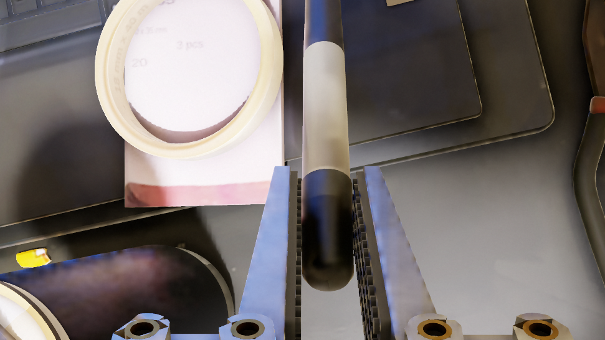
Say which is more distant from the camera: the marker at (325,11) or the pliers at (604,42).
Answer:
pliers
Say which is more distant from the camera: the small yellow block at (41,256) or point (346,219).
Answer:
small yellow block at (41,256)
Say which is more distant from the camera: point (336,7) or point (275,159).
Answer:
point (275,159)
